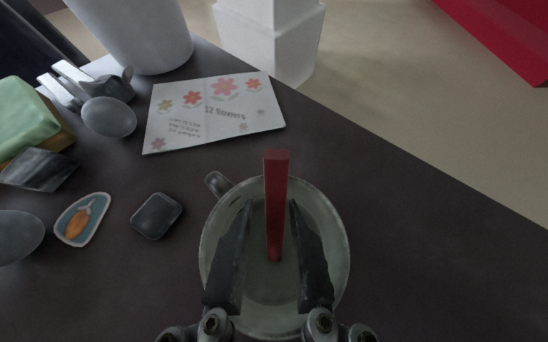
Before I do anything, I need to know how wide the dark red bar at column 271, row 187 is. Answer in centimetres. About 1.6 centimetres
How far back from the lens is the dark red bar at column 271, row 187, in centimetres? About 11.1 centimetres
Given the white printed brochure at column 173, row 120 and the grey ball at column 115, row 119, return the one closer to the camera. The grey ball
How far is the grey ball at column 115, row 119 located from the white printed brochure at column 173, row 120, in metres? About 0.067 metres
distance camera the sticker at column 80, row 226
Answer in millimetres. About 195 millimetres
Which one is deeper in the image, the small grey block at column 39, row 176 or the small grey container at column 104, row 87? The small grey container
